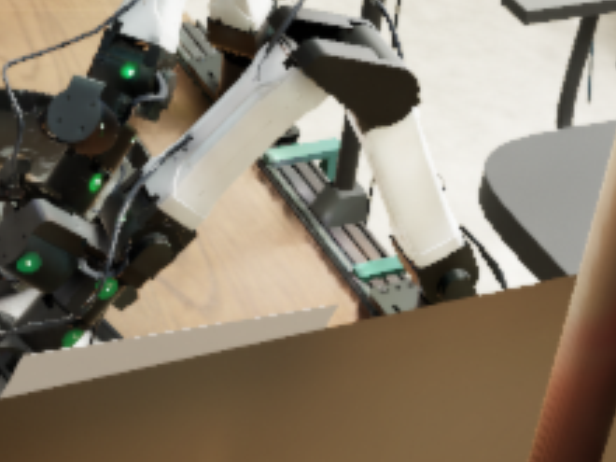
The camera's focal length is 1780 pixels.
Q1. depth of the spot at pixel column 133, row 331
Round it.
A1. The spot at pixel column 133, row 331 has a depth from the camera of 1.9 m.

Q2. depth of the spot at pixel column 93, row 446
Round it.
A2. The spot at pixel column 93, row 446 has a depth from the camera of 0.9 m.

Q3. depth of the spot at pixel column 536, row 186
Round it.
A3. The spot at pixel column 536, row 186 has a depth from the camera of 2.7 m.

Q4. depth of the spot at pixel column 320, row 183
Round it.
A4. The spot at pixel column 320, row 183 has a depth from the camera of 2.1 m.

